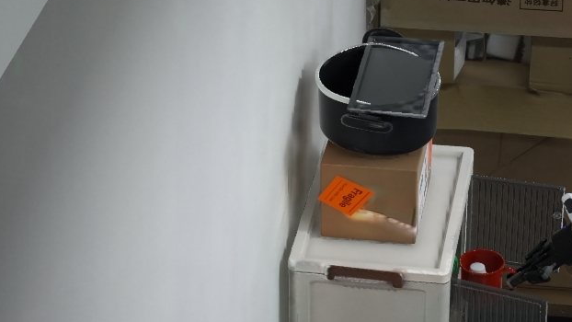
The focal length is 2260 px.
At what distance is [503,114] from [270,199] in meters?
1.26

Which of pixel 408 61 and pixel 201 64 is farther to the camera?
pixel 408 61

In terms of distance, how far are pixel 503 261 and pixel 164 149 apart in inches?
57.08

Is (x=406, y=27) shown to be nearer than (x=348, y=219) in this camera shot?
No

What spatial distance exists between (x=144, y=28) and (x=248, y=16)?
2.453 feet

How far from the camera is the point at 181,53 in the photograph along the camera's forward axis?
3.18 m

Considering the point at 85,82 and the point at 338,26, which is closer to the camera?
the point at 85,82

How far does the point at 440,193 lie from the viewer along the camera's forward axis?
173.27 inches

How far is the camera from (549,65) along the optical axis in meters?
5.21

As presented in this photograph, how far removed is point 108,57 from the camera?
276.7 cm

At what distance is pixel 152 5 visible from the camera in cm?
297.5

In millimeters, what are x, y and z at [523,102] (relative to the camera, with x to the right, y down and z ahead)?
(548, -135, 5212)

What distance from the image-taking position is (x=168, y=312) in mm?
3236

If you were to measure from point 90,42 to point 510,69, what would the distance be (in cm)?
277.9

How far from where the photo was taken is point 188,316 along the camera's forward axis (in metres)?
3.38

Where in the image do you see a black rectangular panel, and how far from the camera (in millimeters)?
[385,83], 4204 millimeters

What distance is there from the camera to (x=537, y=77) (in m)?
5.23

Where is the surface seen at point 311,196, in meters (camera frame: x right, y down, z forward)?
(0.049, 0.068, 4.375)
